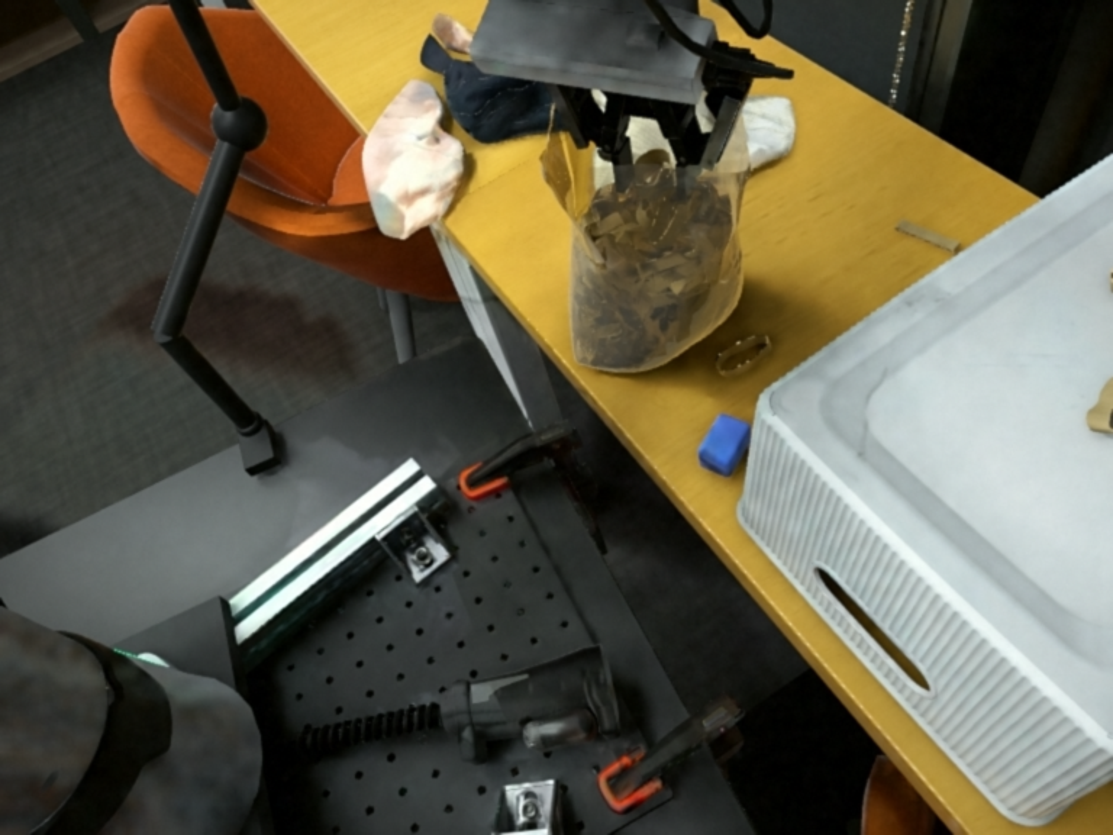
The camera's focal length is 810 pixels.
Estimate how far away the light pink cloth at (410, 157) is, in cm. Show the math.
Physical span: about 11.7 cm
Opposite edges: (365, 179), (454, 137)
Apparent span = sqrt((454 - 365)^2 + (179 - 137)^2) = 98 px
Depth = focal length * physical span / apparent span = 810 * 11.7 / 98 = 96.7 cm
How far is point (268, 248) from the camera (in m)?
2.07
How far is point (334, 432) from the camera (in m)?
0.77
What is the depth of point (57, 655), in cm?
40.8
